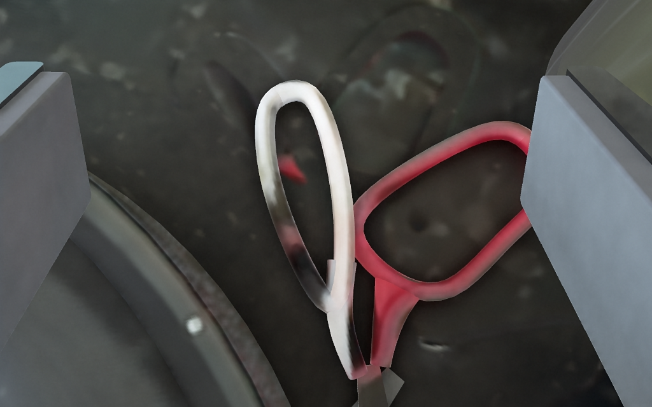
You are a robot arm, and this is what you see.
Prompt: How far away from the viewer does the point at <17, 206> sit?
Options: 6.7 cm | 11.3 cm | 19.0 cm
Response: 6.7 cm

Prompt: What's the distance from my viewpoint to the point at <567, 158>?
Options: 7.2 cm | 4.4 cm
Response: 7.2 cm

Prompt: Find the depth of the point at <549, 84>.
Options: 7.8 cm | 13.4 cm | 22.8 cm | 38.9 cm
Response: 7.8 cm

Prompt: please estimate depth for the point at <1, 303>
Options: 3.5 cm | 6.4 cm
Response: 6.4 cm

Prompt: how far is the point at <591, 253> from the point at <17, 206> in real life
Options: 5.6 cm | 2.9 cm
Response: 5.6 cm

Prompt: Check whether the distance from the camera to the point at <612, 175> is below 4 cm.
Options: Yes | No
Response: No

